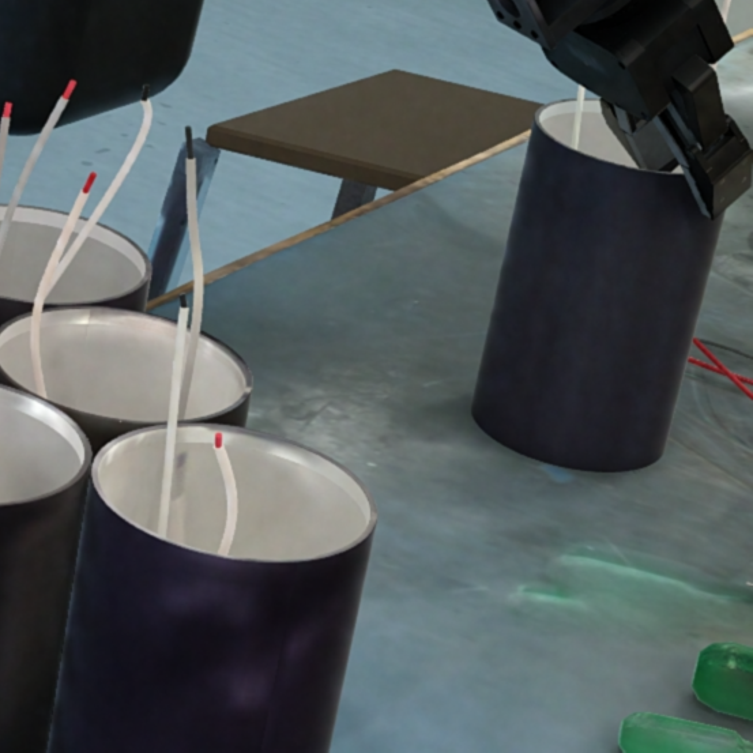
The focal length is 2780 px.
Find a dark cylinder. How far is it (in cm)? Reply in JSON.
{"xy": [552, 342], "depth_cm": 141.5}
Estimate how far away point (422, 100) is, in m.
2.809
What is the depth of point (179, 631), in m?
0.969
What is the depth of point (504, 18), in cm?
128.6
